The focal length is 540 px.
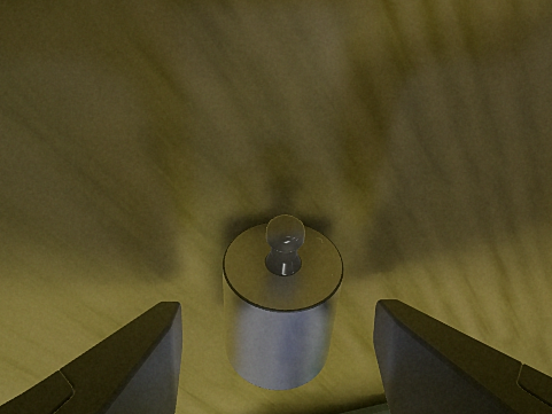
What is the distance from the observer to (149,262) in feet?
0.390

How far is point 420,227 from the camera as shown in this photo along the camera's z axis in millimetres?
116

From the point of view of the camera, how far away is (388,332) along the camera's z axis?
100 mm

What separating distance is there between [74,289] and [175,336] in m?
0.039

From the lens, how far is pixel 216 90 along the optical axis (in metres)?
0.091

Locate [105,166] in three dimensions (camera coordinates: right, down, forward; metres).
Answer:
(-0.032, -0.008, 0.101)

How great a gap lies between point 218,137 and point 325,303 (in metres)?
0.036

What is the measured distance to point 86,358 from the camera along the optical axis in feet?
0.255

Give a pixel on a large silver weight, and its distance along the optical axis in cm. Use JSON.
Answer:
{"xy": [304, 289], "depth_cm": 9.9}

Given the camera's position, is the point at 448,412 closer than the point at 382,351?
Yes

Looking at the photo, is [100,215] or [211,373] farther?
[211,373]

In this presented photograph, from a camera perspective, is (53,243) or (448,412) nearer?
(448,412)

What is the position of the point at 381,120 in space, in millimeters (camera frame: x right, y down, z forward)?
(19, -15, 97)

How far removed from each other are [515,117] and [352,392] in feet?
0.318

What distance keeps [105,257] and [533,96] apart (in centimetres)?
9.0

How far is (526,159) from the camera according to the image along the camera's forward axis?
10.5 cm

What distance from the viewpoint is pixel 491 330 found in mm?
143

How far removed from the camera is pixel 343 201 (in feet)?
0.359
